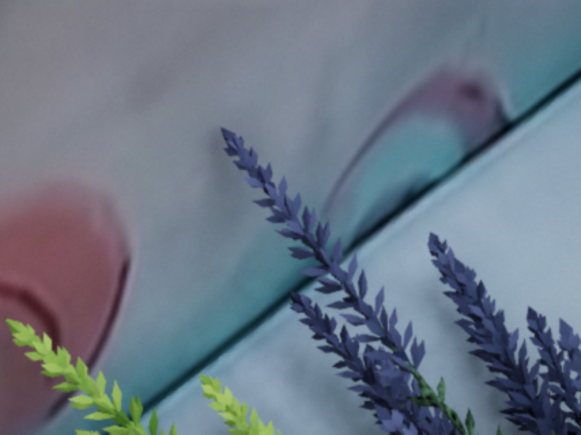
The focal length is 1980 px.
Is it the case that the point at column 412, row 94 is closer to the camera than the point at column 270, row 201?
No
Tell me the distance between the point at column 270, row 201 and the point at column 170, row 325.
~72 mm
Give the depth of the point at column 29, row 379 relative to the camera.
~536 mm
